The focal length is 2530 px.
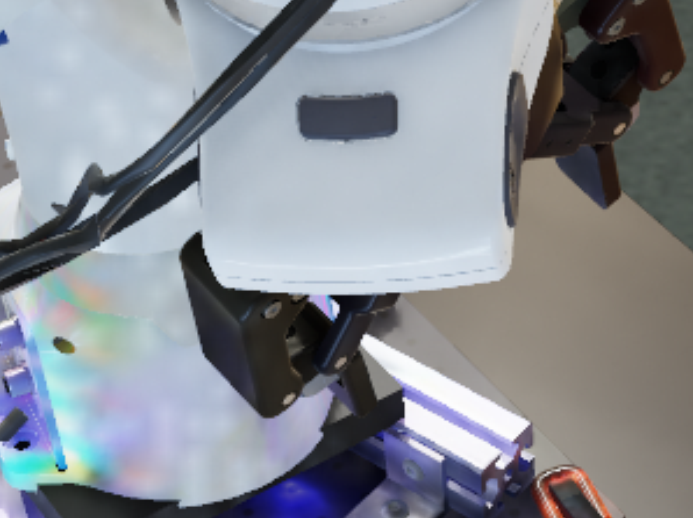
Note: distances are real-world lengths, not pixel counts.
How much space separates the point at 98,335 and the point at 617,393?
0.310m

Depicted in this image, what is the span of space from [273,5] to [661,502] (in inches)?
29.48

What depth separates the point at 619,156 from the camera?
2.568 m

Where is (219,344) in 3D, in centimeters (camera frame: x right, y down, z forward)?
(-3.2, 2.2, 64.8)

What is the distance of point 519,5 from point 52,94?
19.85 inches

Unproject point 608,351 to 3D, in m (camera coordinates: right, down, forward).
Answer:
(0.135, 0.048, 1.306)

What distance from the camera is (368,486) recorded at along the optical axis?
121.8cm

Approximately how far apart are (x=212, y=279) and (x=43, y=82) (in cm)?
39.5

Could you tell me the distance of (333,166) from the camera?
0.521m

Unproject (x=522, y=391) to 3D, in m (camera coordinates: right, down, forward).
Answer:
(0.090, 0.068, 1.288)

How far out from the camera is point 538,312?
4.369 ft

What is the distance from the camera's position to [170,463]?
113.0 cm

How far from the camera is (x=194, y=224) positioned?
41.54 inches

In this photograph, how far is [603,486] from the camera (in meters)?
1.236

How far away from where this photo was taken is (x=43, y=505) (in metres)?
1.158

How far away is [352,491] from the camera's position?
3.991ft
